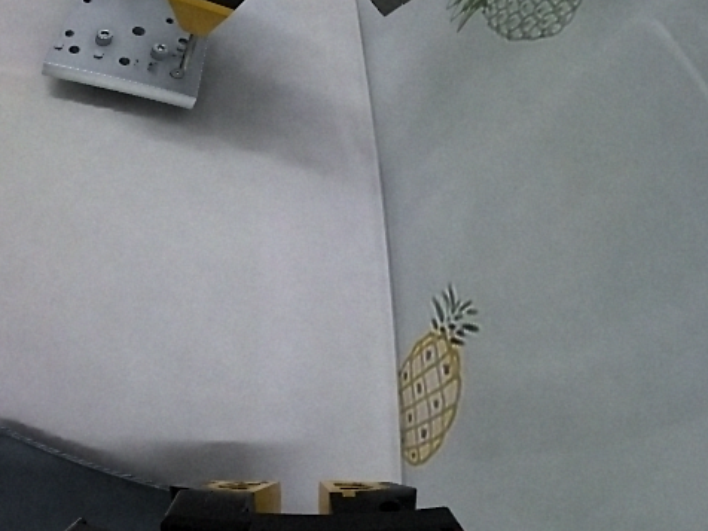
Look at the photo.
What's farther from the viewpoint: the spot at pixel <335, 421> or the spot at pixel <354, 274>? The spot at pixel <354, 274>
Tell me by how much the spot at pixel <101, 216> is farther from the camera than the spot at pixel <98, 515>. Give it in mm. About 61mm
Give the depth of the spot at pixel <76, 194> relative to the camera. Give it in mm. About 236mm
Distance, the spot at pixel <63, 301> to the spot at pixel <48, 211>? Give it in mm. About 62mm
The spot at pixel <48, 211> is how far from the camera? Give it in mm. About 221mm
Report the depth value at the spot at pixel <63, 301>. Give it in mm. About 213mm
